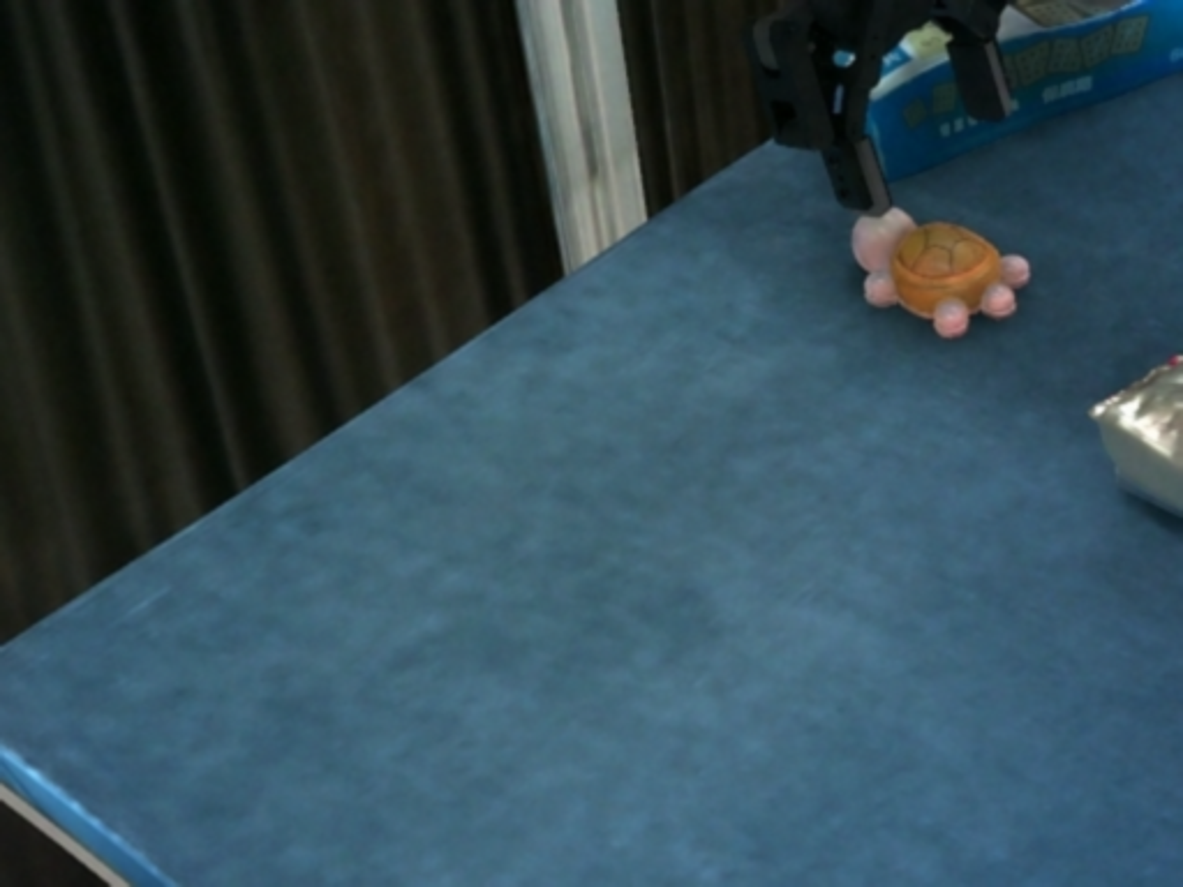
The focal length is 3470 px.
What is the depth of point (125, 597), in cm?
146.3
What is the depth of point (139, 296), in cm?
154.2
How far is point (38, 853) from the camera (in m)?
1.634
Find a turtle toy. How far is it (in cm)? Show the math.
Position in the image: (962, 280)
Edges: (852, 236), (1014, 309)
Apparent size = √((1014 − 852)² + (309 − 236)²) = 178 px
Actual size ≈ 8.2 cm
Distance = focal length × actual size / apparent size = 3470 × 8.2 / 178 = 159.9 cm
